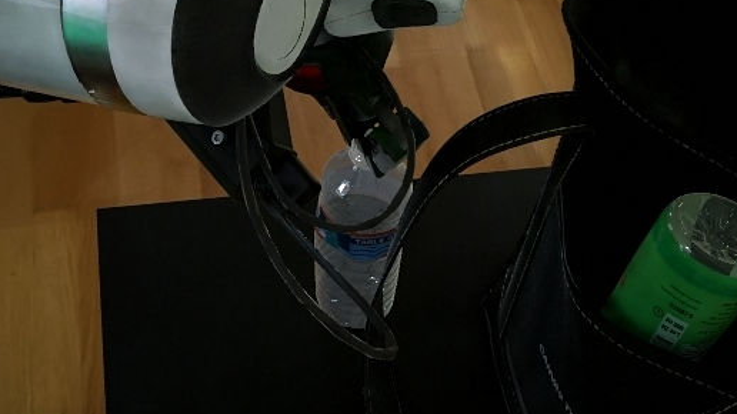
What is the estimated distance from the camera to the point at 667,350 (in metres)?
0.586

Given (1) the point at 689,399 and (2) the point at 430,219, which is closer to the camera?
(1) the point at 689,399

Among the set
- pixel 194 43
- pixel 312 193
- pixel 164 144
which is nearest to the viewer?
pixel 194 43

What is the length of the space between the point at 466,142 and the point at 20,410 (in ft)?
2.733

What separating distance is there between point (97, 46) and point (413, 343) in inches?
19.55

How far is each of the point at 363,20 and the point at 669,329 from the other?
246 mm

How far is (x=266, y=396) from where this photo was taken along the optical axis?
2.588 feet

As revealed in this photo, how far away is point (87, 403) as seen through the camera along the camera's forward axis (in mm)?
1253

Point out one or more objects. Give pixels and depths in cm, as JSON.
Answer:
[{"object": "green drink container", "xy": [713, 231], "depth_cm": 57.2}]

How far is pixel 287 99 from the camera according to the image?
159.2cm

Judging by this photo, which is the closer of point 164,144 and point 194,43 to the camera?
point 194,43

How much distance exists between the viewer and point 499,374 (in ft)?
2.661

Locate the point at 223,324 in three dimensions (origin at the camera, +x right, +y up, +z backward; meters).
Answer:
(-0.116, -0.094, -0.824)

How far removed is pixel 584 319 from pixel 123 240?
0.429 metres

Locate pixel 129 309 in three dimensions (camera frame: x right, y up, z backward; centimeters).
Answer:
(-19.1, -8.2, -82.6)

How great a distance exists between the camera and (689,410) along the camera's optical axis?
583 millimetres

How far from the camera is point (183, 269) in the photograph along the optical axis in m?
0.854

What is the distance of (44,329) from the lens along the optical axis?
1.311 meters
